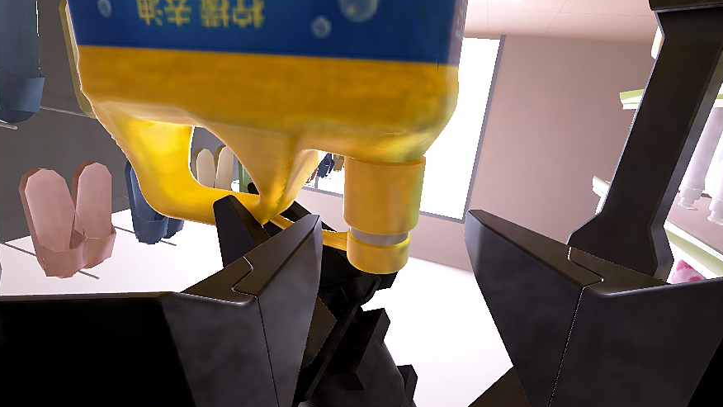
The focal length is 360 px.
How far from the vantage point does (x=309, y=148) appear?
133 mm

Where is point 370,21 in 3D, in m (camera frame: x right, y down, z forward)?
(0.002, -0.050, 0.098)

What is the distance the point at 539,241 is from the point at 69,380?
0.275 feet

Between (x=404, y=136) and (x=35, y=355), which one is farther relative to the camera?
(x=404, y=136)

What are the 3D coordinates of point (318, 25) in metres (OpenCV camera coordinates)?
(-0.012, -0.051, 0.102)

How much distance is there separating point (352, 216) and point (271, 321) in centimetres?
7.8

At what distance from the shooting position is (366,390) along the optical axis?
174 mm

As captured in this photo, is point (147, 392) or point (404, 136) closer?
point (147, 392)

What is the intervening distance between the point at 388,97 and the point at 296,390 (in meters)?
0.125

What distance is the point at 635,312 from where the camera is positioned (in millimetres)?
49

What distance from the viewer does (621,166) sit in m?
0.305

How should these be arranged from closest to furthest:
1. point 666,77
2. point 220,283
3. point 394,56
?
point 220,283, point 394,56, point 666,77

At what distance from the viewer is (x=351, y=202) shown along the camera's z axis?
14.0cm

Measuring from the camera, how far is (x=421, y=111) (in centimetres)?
10.3

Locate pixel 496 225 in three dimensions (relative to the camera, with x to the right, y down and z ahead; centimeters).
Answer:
(3.4, 0.6, 9.1)

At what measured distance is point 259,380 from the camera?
0.062 m

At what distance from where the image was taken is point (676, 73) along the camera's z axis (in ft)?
0.907

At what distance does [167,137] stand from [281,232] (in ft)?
0.388

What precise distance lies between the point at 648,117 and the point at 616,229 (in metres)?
0.094

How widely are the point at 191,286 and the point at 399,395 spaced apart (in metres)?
0.161

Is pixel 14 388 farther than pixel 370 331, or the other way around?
pixel 370 331

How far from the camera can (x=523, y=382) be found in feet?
0.264

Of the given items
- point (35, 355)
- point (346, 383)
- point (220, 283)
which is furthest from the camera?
point (346, 383)
